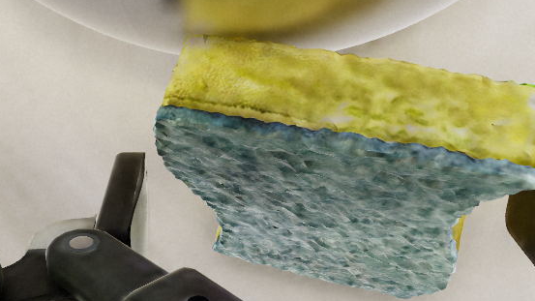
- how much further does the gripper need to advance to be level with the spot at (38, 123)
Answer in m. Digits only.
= 0.081
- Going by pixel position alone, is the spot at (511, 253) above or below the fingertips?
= below
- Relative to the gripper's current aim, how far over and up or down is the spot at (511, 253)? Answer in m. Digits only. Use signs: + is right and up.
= (0.072, -0.050)
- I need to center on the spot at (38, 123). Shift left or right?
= left
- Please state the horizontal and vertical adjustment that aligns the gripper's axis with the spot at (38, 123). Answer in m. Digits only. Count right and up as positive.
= (-0.091, -0.020)
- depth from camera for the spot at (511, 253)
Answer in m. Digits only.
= 0.226
